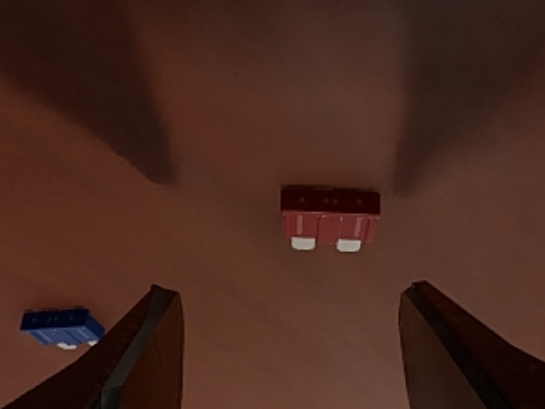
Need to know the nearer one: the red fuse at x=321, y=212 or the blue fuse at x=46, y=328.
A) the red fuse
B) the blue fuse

A)

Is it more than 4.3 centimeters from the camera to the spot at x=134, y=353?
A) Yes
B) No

A)

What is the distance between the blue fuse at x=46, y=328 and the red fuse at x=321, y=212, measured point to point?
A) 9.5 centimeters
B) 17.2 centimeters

A)

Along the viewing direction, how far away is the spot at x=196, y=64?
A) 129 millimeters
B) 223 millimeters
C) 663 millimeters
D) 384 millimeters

A)

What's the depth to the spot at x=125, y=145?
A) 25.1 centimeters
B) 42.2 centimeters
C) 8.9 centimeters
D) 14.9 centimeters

D)

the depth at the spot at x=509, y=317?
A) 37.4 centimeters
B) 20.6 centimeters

B)

